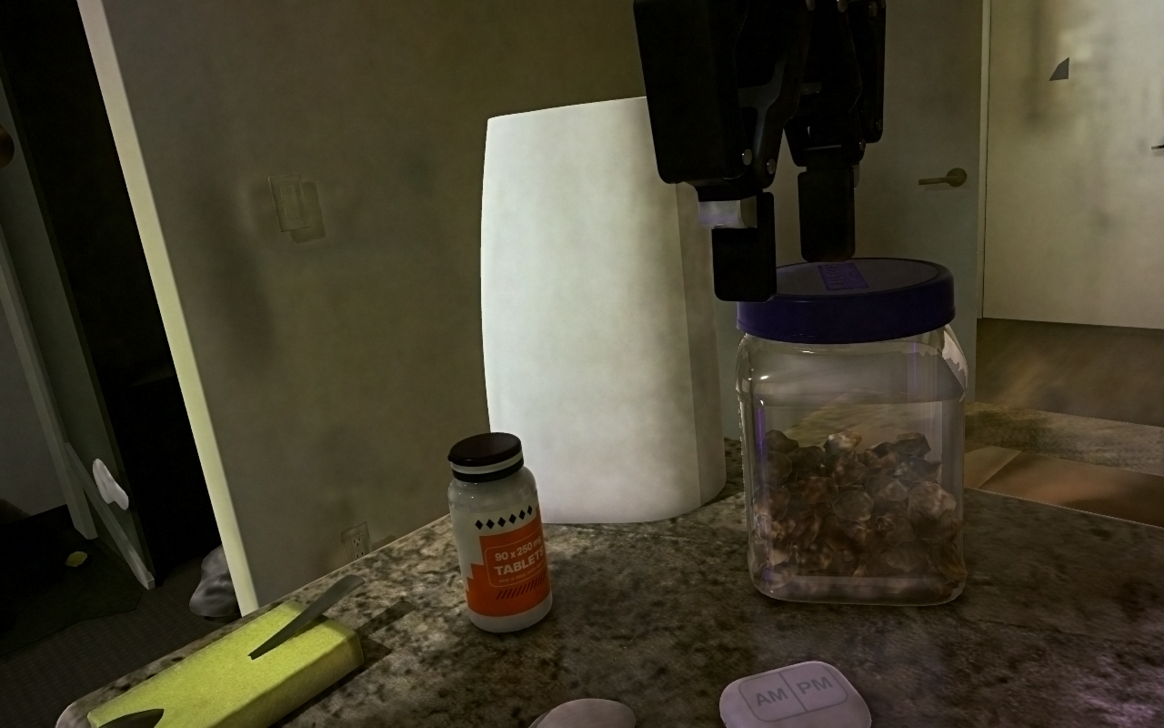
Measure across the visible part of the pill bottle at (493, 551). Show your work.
True span ≈ 4.9 cm
Opposite edges: (458, 558), (544, 543)
Span in the image = sqrt((544 - 458)^2 + (558 - 543)^2) = 87 px
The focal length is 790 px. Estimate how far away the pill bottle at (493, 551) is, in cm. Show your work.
Depth = focal length * true span / span in the image = 790 * 4.9 / 87 = 44.5 cm
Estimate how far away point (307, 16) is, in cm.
165.8
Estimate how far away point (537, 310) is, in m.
0.518
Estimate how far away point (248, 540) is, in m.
1.695
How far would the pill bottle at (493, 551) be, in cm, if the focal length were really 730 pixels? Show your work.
Depth = focal length * true span / span in the image = 730 * 4.9 / 87 = 41.1 cm
